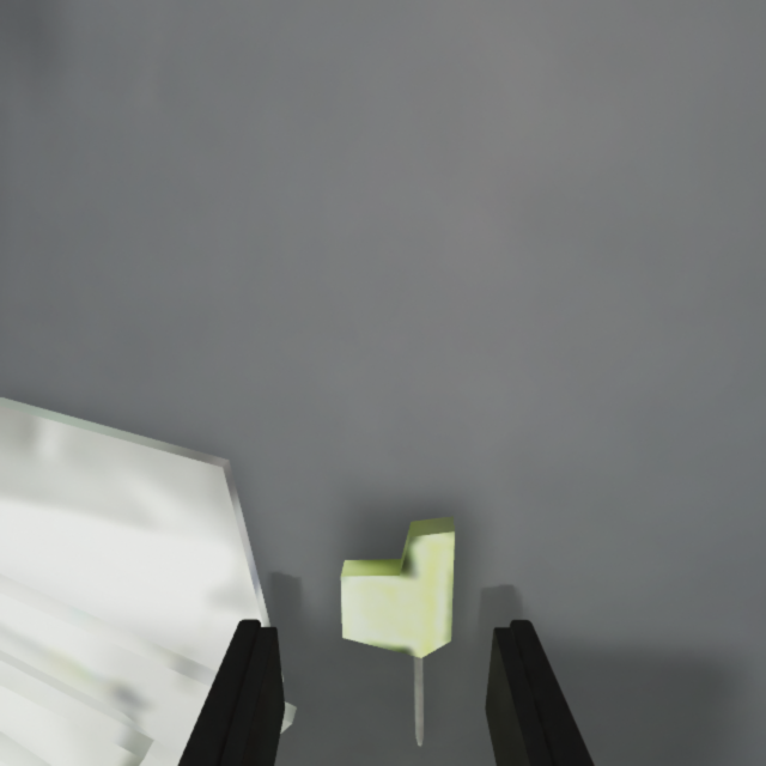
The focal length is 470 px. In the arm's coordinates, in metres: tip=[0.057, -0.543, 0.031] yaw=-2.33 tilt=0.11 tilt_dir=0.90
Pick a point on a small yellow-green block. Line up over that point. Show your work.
Small yellow-green block: pixel (412, 603)
Spot straight below the gripper: (390, 620)
Gap right in the picture ≈ 0.004 m
Gap up in the picture ≈ 0.006 m
Picture right, in the arm's axes = (cos(yaw), sin(yaw)) = (cos(-2.33), sin(-2.33)) = (-0.688, -0.725)
Picture up, in the arm's axes = (-sin(yaw), cos(yaw)) = (0.725, -0.688)
Move = gap right × picture right + gap up × picture up = 0.004 × (-0.688, -0.725) + 0.006 × (0.725, -0.688) = (0.002, -0.007) m
New position = tip + move = (0.057, -0.543) + (0.002, -0.007) = (0.059, -0.550) m
Length of the move = √(0.002² + (-0.007)²) = 0.007 m
Lined up before the move (within 0.02 m)? 0.007 < 0.02, so yes
